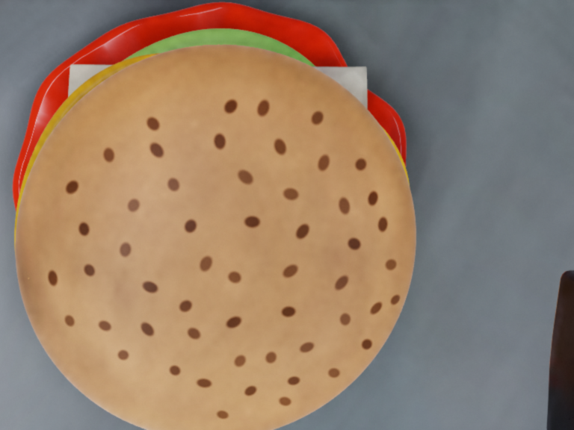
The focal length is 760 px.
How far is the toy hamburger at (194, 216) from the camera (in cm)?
11.6
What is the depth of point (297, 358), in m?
0.113
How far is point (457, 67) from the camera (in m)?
0.166
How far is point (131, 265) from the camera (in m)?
0.109
